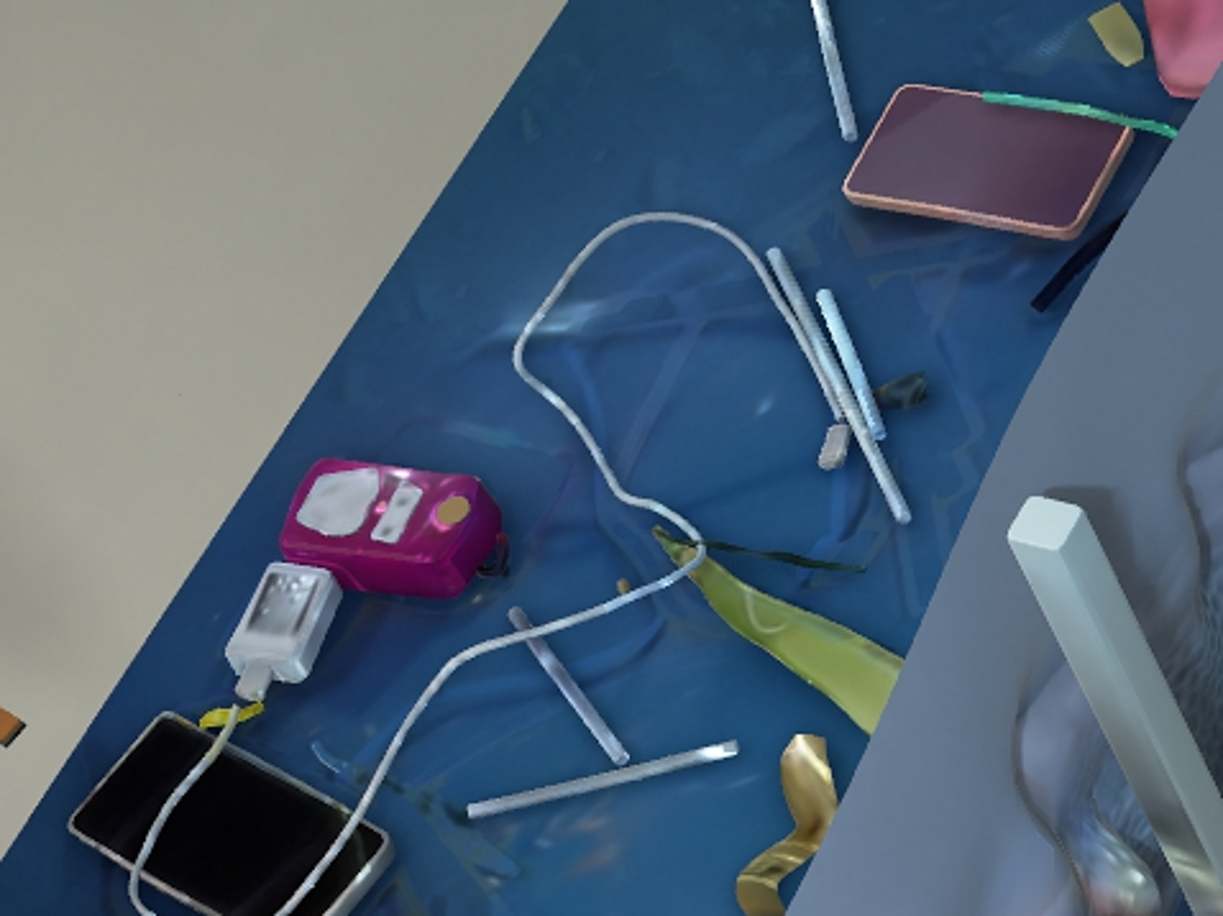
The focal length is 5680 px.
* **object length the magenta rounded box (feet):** 0.4
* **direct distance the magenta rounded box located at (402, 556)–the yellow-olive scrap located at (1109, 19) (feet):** 1.5
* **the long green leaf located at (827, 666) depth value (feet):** 8.6
